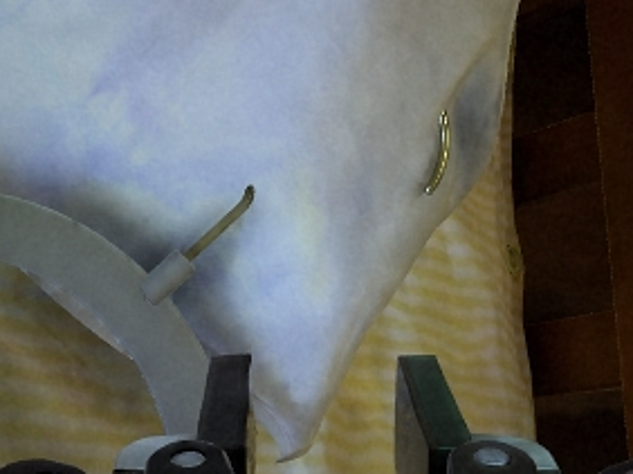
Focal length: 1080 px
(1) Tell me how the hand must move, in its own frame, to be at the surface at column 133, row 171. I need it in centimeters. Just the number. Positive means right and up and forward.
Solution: -4.5, 2.0, 10.2
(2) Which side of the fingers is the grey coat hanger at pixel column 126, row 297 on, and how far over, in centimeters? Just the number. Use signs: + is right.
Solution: -4.5
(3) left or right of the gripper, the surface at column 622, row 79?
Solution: right
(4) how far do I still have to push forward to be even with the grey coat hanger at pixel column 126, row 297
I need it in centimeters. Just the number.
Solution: 8.3
